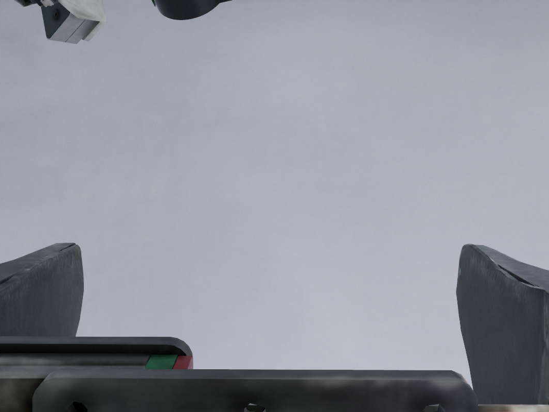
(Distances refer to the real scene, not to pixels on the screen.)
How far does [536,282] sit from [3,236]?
752 mm

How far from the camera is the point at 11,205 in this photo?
834 millimetres

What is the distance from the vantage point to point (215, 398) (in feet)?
0.289

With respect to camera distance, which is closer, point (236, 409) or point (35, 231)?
point (236, 409)

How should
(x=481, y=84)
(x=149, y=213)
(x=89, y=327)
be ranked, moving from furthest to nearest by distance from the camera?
(x=481, y=84) > (x=149, y=213) > (x=89, y=327)

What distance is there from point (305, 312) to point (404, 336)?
103 mm

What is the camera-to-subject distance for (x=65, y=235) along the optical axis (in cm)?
82.2

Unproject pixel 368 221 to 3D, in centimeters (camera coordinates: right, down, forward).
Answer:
(10.2, 1.7, 85.8)

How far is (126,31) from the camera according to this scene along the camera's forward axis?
0.961 meters

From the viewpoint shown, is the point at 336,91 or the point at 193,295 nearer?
the point at 193,295

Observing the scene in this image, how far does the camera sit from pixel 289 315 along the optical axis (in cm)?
79.8

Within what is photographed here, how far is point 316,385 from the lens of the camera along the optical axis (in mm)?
88

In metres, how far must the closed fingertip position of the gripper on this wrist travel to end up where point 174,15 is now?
0.414

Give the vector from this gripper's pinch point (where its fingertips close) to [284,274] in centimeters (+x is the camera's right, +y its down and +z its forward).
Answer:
(1.2, 4.8, 63.6)

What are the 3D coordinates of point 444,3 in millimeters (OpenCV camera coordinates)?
(221, -263, 1022)

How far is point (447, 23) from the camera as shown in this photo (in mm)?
1006

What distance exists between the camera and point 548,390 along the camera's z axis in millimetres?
125

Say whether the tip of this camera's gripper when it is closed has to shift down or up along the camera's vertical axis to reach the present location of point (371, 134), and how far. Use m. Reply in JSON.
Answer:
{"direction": "up", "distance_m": 0.107}

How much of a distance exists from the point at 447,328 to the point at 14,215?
0.465 metres

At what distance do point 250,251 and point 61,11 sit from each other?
13.45 inches

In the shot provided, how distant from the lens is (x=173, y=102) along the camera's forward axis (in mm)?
915

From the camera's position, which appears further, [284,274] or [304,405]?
[284,274]

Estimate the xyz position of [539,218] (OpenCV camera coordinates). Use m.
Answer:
(0.296, 0.014, 0.877)

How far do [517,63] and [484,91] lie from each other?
6.7cm

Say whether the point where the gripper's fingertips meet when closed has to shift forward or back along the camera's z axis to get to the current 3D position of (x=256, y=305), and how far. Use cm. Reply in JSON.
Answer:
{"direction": "forward", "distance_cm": 61.7}

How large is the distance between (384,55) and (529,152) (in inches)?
8.32

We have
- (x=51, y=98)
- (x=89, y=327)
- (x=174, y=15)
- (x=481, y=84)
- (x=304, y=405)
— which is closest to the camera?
(x=304, y=405)
